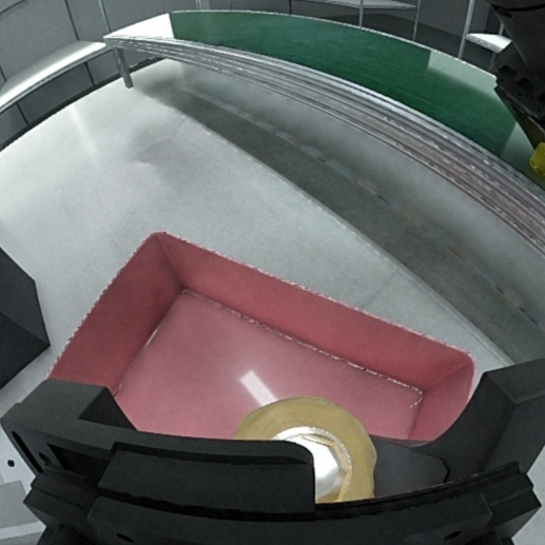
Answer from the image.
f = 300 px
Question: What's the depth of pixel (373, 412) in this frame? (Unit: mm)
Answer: 271

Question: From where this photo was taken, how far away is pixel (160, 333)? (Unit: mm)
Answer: 337

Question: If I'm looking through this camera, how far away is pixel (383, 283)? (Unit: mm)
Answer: 355

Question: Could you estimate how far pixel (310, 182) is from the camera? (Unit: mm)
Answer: 463

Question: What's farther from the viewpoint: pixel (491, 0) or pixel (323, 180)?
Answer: pixel (323, 180)

